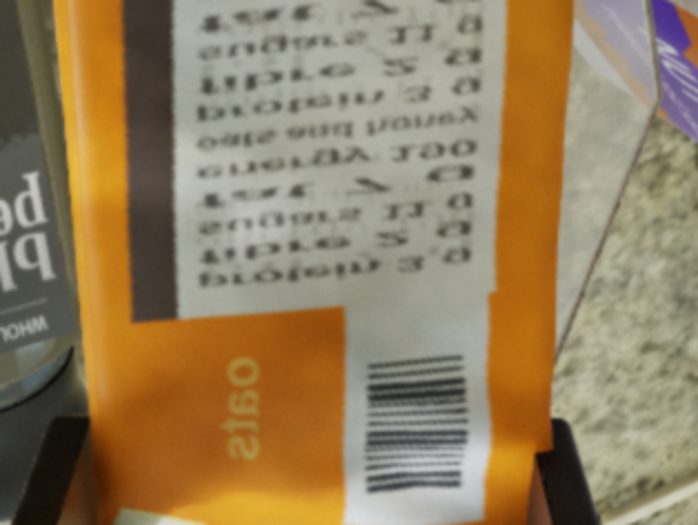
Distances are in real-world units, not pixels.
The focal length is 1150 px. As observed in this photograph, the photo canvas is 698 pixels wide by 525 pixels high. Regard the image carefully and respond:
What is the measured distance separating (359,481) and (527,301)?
35mm

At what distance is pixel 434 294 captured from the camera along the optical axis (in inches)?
6.10

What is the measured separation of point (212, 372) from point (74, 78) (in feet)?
0.147

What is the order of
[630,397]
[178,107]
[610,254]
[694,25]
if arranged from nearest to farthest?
[178,107]
[694,25]
[610,254]
[630,397]

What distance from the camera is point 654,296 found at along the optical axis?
45.1cm

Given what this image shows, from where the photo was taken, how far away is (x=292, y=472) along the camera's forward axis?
0.164 m

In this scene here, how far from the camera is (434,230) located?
5.97 inches

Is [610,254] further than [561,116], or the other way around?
[610,254]

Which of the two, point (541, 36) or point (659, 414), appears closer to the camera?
point (541, 36)

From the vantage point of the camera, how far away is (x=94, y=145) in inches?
5.50

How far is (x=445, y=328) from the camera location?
0.514ft

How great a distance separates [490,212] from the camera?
0.498ft

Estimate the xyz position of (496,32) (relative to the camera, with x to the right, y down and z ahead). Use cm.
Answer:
(1.8, -2.9, 14.2)

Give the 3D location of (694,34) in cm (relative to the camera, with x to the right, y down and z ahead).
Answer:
(7.2, -4.8, 24.0)

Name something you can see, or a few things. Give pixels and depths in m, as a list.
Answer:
- wooden stick (610, 519): 0.517 m

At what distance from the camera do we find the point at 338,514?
0.167 metres

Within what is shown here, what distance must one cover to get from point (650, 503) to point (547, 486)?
39.1cm

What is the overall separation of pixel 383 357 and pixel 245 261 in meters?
0.023
